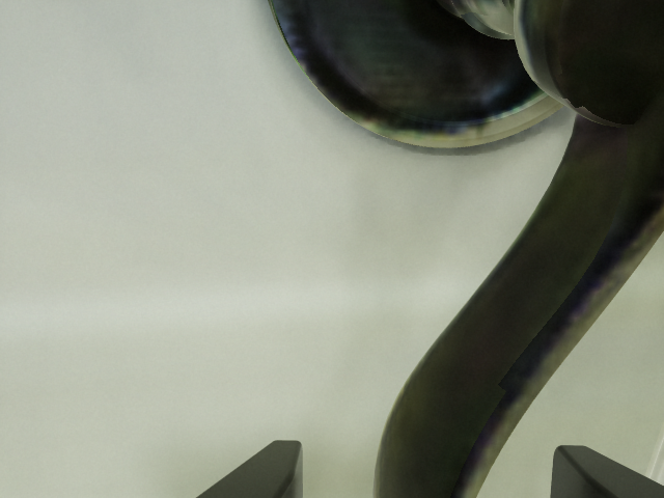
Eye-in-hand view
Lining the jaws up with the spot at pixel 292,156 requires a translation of 2.1 cm left and 4.4 cm up.
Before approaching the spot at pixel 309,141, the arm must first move 1.8 cm left and 4.6 cm up.
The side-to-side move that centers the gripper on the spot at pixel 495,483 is 2.4 cm right.
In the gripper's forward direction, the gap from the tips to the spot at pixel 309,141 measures 2.9 cm.
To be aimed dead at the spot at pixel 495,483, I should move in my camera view down.
